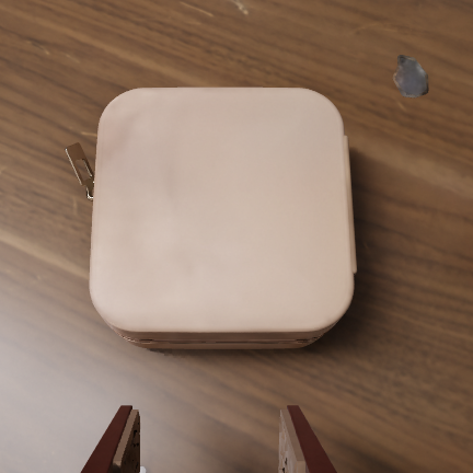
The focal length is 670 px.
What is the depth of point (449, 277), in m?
0.296
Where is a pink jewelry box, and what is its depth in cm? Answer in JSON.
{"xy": [193, 234], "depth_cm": 24.6}
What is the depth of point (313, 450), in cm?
16.5
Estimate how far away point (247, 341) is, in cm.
25.9
